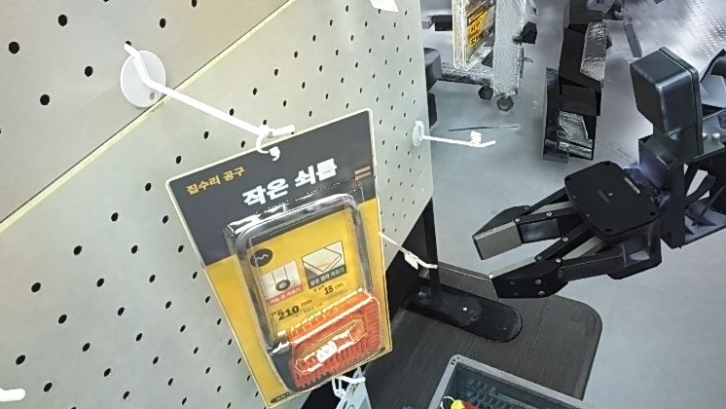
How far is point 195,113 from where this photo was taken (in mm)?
380

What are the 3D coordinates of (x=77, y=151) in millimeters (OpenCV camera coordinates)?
(-157, -29, 310)

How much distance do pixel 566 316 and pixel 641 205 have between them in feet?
1.913

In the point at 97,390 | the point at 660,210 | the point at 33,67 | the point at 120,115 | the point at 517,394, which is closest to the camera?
the point at 33,67

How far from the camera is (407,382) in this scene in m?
0.922

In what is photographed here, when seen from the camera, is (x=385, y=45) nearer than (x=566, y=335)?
Yes

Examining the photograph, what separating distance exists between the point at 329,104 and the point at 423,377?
0.561m

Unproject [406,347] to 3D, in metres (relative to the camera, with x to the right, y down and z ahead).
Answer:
(0.074, 0.244, 0.970)

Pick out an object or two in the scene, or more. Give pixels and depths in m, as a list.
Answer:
- clear package (469, 42): 0.582 m
- basket (456, 364): 0.770 m

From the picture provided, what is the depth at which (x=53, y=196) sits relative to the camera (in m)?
0.303

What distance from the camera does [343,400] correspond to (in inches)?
20.83

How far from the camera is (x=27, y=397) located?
0.318 m

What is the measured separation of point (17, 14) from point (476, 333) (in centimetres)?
84.3

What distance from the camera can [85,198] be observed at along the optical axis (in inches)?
12.62

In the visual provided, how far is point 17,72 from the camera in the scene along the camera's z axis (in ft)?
0.888

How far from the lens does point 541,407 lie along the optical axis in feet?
2.816

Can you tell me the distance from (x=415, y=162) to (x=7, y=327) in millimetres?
536

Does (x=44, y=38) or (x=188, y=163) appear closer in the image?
(x=44, y=38)
